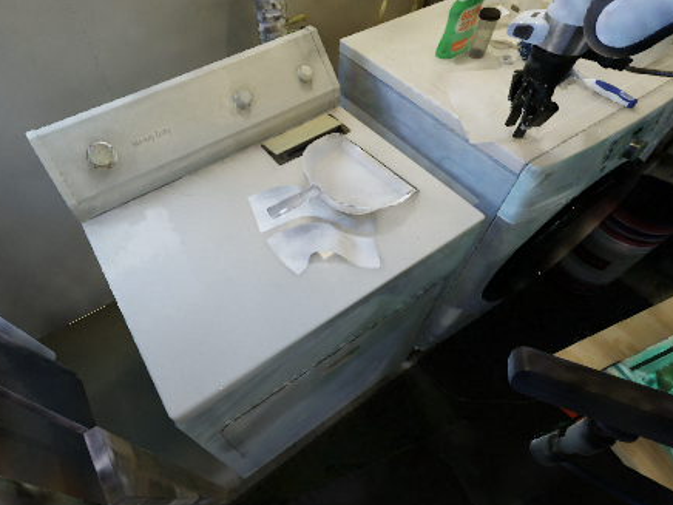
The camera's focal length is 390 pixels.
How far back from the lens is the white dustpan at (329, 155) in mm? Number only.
962
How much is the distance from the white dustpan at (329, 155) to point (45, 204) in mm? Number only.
985
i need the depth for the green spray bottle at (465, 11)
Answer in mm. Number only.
997
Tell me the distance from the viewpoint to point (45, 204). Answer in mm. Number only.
1181
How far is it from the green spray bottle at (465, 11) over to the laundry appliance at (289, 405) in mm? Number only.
1057
